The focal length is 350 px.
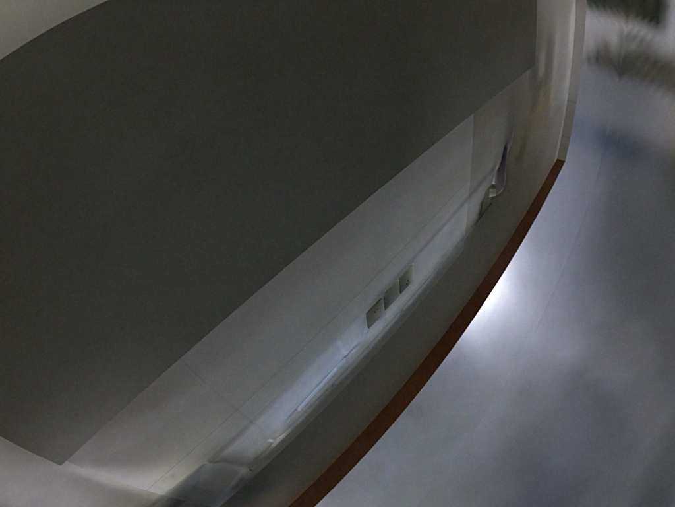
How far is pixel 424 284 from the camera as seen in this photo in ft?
4.59

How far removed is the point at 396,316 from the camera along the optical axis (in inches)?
51.74

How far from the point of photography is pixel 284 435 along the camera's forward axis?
104.9cm

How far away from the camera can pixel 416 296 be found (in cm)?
136.2

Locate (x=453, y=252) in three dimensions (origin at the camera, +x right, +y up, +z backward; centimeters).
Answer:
(52.1, 0.4, -148.9)

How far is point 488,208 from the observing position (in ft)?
5.42

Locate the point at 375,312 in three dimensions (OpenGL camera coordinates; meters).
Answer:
(0.126, -0.197, -1.137)

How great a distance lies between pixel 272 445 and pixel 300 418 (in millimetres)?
136

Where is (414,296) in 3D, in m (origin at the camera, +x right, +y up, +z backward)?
(0.313, -0.172, -1.366)

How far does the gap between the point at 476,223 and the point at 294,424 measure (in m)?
1.22

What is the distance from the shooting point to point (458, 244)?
151.7 centimetres

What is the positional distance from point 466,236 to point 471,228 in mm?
68

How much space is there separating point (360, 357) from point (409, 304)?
0.973ft

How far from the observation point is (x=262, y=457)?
3.282 ft

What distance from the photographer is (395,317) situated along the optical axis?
4.306 feet

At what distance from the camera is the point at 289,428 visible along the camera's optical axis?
3.490ft

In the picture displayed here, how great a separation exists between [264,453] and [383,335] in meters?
0.61
